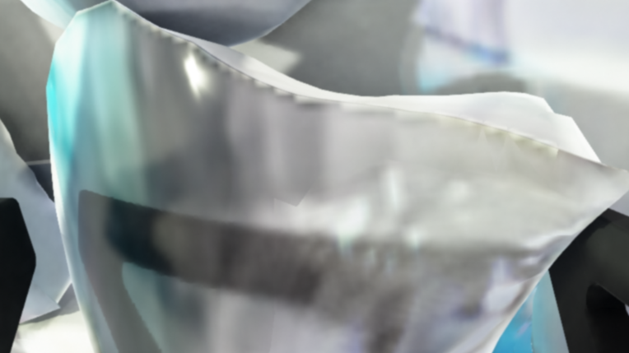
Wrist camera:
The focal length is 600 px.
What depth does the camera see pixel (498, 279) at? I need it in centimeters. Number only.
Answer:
9.1
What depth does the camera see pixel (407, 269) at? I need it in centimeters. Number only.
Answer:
8.8
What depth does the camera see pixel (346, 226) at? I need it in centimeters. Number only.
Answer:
8.6
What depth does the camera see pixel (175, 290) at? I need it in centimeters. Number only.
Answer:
9.6
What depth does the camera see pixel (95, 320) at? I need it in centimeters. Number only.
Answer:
11.2
